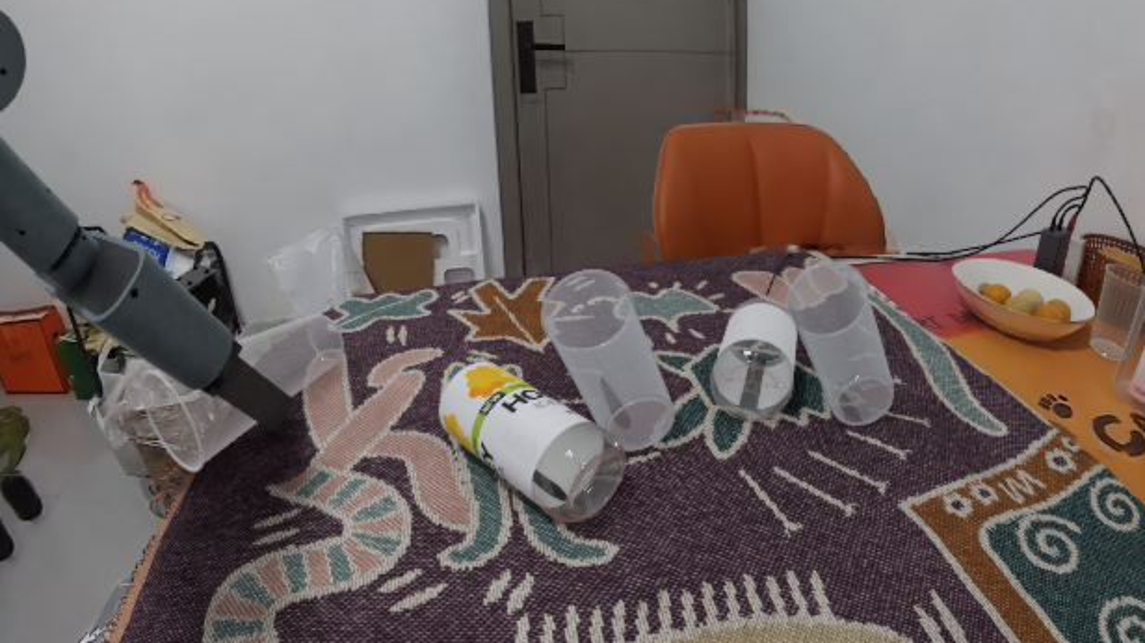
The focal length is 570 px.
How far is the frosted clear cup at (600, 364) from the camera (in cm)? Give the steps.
True span ~ 6.0 cm
Edges: (572, 379), (648, 341)
Span in pixels = sqrt((648 - 572)**2 + (379 - 341)**2) = 85 px
Distance from the camera = focal length * true span / span in pixels = 570 * 6.0 / 85 = 40.2 cm
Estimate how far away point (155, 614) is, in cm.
23.1
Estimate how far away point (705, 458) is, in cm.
35.2
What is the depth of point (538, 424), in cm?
30.9
